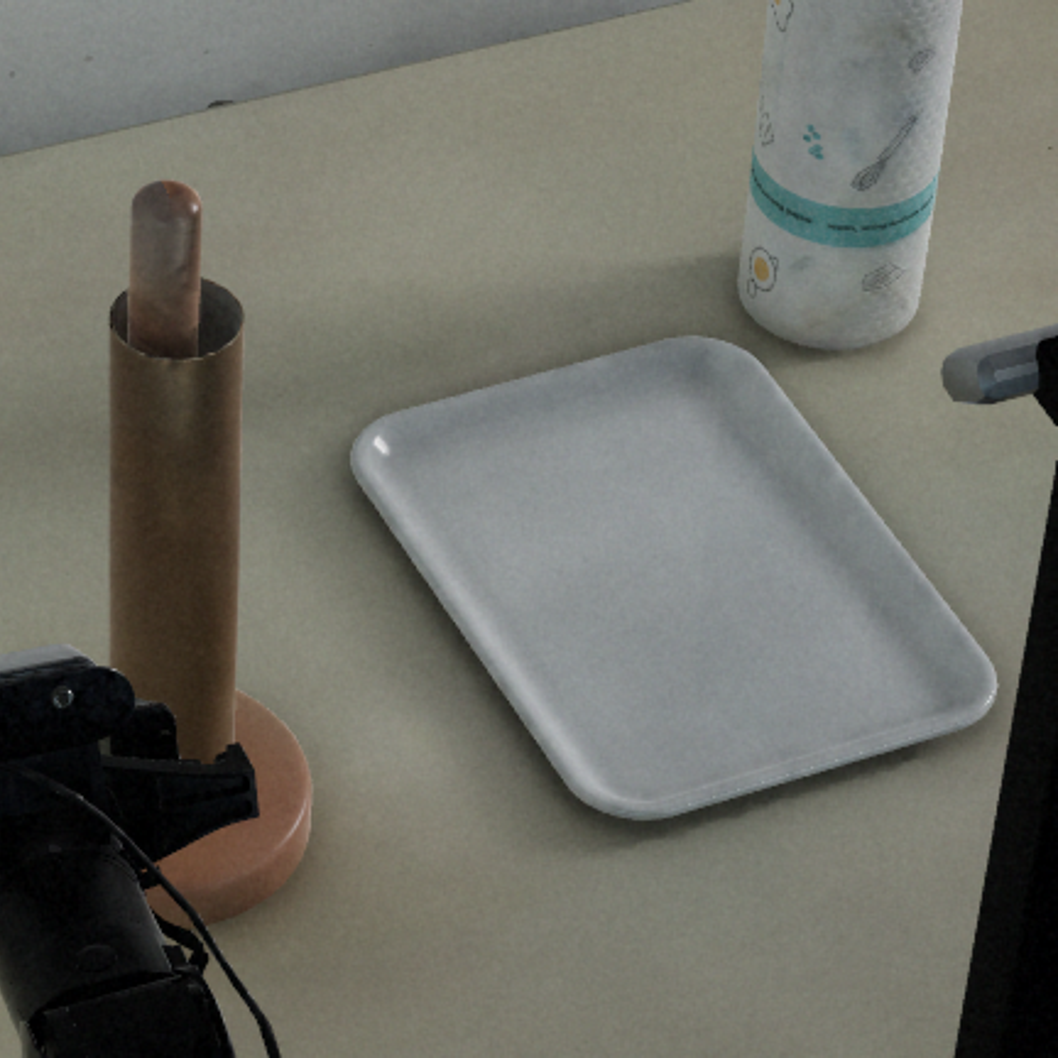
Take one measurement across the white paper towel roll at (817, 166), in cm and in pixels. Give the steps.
Actual size ~ 8.0 cm
Opposite edges: (752, 159), (937, 179)
Size in pixels = sqrt((937 - 752)**2 + (179 - 159)**2) = 186 px
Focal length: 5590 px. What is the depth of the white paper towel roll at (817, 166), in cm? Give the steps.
Distance = focal length * actual size / size in pixels = 5590 * 8.0 / 186 = 240.4 cm
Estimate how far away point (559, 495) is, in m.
2.391
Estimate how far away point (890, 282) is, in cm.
245.0
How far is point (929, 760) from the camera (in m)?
2.281
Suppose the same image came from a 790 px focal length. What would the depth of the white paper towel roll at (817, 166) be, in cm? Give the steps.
Distance = focal length * actual size / size in pixels = 790 * 8.0 / 186 = 34.0 cm
